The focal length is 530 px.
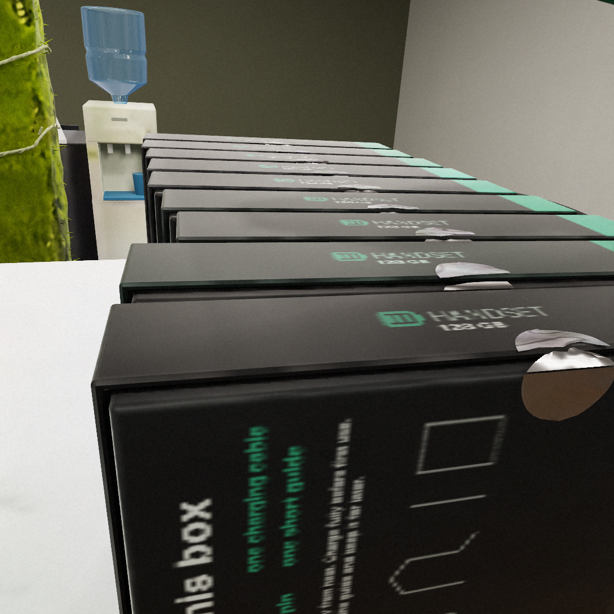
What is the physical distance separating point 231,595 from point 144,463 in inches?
1.74

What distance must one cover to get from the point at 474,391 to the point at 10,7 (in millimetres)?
1517

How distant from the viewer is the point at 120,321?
12.2 cm

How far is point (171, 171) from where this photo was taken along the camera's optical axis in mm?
296

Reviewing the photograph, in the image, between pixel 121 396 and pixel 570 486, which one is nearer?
pixel 121 396

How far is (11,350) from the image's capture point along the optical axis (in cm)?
74.1

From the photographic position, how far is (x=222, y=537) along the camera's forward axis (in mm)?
116

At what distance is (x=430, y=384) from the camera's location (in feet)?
0.37

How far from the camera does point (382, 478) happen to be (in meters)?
0.12

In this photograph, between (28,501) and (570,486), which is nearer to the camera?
(570,486)

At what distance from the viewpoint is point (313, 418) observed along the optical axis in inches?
4.26

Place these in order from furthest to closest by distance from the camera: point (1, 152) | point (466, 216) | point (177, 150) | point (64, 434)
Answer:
point (1, 152), point (64, 434), point (177, 150), point (466, 216)

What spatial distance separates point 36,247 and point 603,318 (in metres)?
1.57

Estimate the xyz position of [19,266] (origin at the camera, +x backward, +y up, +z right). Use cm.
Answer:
(-102.9, 7.7, -54.6)

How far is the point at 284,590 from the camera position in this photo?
0.417 feet

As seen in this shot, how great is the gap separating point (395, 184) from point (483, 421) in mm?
202

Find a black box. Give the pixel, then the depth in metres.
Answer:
(479, 319), 0.134 metres

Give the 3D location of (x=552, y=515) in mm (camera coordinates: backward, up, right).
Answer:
(-139, -55, 65)
